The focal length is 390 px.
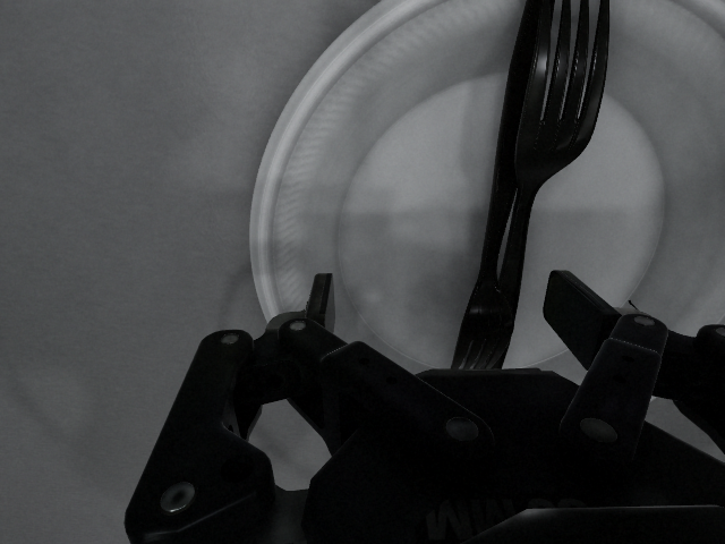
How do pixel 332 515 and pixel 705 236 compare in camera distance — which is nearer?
pixel 332 515

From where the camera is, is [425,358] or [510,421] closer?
[510,421]

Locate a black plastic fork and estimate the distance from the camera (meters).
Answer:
(535, 164), 0.146 meters

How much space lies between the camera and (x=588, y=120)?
0.135m

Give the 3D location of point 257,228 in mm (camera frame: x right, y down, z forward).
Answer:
(-43, -18, 161)

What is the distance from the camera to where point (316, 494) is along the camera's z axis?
0.069m

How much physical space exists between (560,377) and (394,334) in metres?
0.124

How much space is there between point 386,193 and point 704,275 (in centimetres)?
15.0

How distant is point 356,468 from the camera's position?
73 millimetres

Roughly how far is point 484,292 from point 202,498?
14.9 cm

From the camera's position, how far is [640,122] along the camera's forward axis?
0.541 ft

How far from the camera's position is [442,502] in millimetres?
66

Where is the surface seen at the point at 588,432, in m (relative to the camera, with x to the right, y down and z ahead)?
(0.041, 0.029, 0.071)

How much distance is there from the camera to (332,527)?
0.063 meters

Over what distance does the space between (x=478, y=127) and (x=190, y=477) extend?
161 mm

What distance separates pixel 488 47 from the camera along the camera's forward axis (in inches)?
5.76

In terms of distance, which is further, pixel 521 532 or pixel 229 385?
pixel 229 385

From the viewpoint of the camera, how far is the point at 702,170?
0.533 feet
